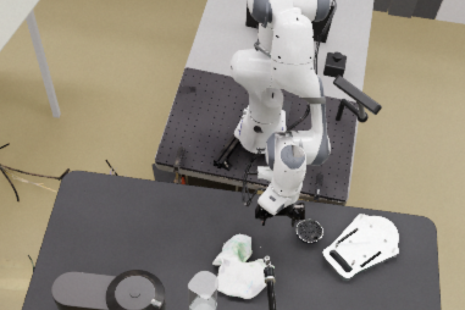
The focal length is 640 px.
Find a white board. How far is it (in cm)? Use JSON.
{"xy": [365, 241], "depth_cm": 213.3}
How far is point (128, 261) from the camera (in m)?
2.02
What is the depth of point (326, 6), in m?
1.64
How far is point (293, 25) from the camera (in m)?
1.58
